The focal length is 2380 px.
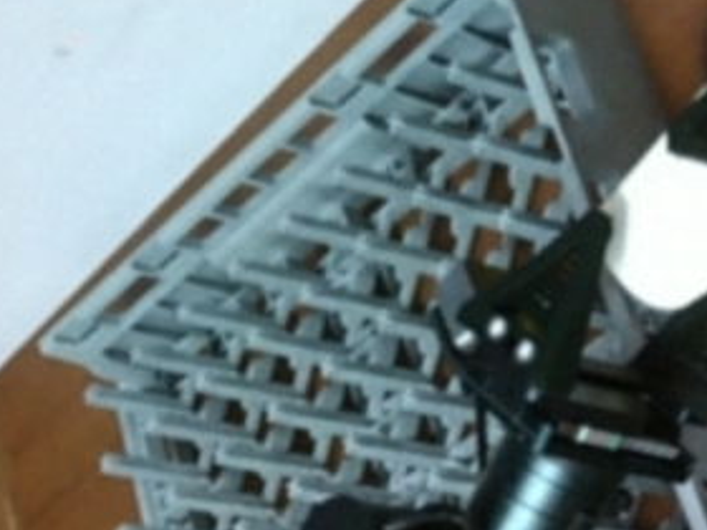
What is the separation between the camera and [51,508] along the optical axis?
69.23 inches

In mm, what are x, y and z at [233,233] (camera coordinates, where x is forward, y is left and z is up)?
(1555, 79, 21)

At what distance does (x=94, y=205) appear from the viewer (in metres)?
1.705

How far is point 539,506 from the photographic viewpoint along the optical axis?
3.470 feet

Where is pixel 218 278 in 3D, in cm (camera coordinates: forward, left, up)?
(161.2, 9.2, -0.9)

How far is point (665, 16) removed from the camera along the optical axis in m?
1.389

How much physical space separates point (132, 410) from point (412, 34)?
31.7 centimetres

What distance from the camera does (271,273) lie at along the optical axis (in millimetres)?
1512

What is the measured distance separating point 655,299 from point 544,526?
11.3 cm

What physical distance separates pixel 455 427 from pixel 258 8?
32.8 centimetres

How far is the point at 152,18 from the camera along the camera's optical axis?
1.554 m

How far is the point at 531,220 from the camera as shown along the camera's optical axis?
133.3cm

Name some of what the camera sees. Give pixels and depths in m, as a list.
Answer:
- grey dishwasher rack (622, 122): 1.340 m

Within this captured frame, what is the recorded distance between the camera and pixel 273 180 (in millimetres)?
1524

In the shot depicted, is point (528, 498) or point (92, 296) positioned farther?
point (92, 296)

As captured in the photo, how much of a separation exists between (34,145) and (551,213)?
1.353ft
